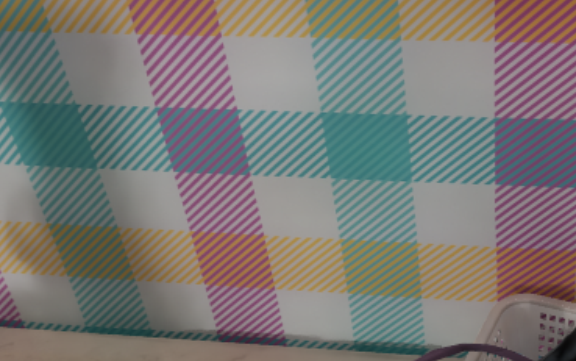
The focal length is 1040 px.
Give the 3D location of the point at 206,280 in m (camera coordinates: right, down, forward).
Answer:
(-0.097, 0.120, 1.264)

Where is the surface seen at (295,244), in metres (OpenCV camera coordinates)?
(0.009, 0.073, 1.192)

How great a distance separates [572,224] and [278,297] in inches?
14.54

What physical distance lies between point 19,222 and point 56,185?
90mm

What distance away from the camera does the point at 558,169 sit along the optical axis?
40.90 inches

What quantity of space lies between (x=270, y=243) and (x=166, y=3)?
313mm

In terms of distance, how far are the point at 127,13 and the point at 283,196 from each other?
0.256m

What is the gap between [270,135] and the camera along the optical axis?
1.096m

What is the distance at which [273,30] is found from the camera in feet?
3.316

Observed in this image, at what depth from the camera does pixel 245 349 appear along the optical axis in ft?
4.208

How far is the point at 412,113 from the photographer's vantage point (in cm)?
103.5

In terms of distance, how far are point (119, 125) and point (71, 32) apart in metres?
0.116

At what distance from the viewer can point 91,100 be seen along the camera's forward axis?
1.122 m

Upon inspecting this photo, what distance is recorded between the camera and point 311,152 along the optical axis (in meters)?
1.098

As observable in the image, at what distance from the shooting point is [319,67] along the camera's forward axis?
1027 millimetres

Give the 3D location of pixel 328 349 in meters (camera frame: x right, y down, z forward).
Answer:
(0.050, 0.210, 1.297)

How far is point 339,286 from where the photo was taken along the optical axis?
1221 millimetres
